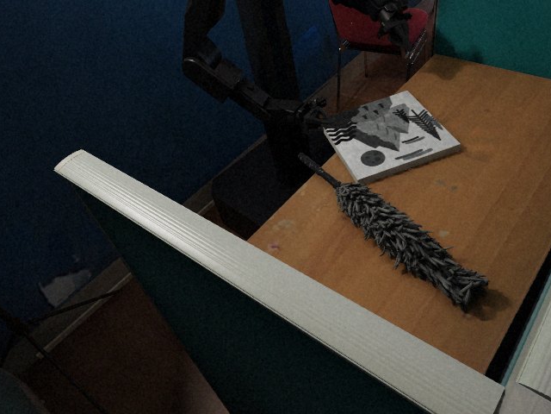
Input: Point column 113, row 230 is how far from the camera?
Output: 67.3 cm.
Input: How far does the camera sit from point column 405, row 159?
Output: 117.6 cm.
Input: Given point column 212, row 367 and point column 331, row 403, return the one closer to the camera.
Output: Point column 331, row 403.
